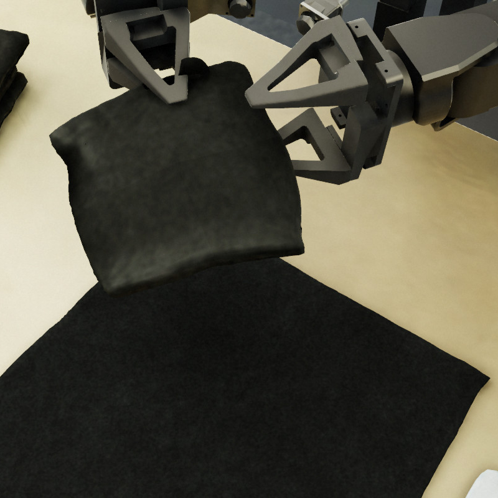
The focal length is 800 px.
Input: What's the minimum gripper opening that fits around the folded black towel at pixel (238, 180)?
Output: About 15.8 centimetres.
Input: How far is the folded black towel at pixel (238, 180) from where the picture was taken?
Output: Around 55.1 centimetres.
